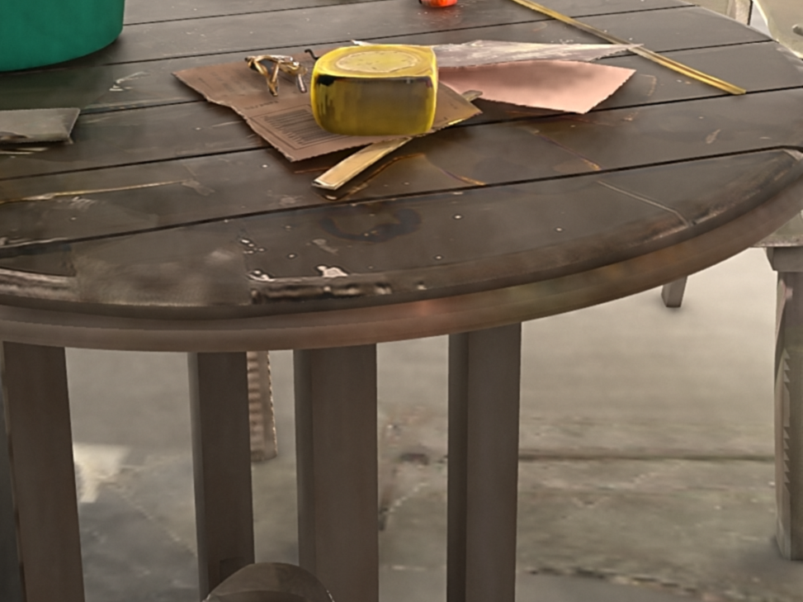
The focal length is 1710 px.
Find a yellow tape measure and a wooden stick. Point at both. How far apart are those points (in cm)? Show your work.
Yellow tape measure: at (345, 90), depth ≈ 100.0 cm
Wooden stick: at (354, 164), depth ≈ 97.1 cm
Difference in the image plane ≈ 4.4 cm
Depth difference = 100.0 − 97.1 = 2.9 cm
Straight-line distance = √(difference in the image plane² + depth difference²) = √(4.4² + 2.9²) = 5.3 cm
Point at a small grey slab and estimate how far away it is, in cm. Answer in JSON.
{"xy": [50, 119], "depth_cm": 106.5}
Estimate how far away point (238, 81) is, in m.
1.137
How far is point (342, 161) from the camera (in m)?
0.979
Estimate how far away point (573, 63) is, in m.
1.164
